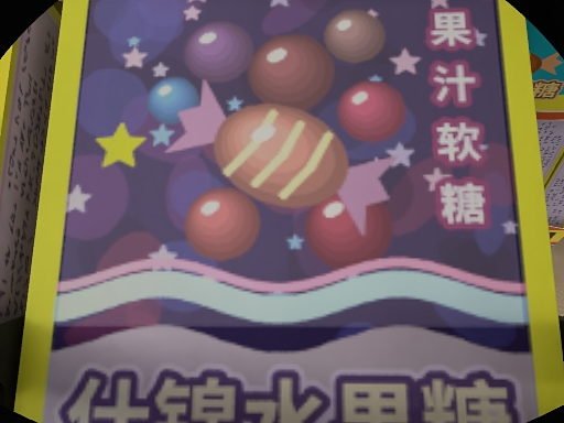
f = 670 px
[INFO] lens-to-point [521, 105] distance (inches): 5.2
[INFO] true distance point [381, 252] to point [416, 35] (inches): 1.8
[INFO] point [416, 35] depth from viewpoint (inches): 5.4
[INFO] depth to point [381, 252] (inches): 4.9
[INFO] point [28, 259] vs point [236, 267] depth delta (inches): 0.8
